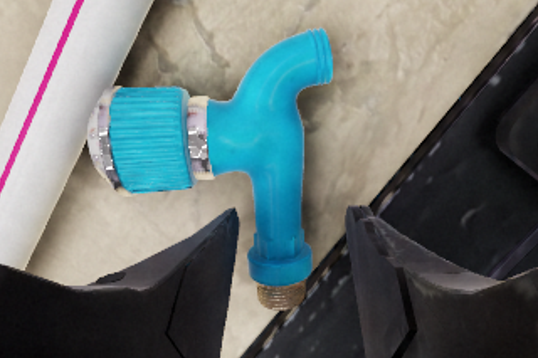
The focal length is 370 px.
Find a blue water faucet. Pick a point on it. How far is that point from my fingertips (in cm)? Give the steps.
Where the fingertips would meet: at (298, 202), depth ≈ 14.8 cm
Blue water faucet: at (242, 133), depth ≈ 12.8 cm
Ahead = object depth - fingertip depth = 12.8 - 14.8 = -2.0 cm
Right of the fingertips ≈ -1.8 cm
Down from the fingertips ≈ -2.5 cm
Distance = √(ahead² + right² + down²) = √((-2.0)² + (-1.8)² + (-2.5)²) = 3.7 cm
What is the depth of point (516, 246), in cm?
16.8
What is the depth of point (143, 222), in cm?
16.6
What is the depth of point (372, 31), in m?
0.146
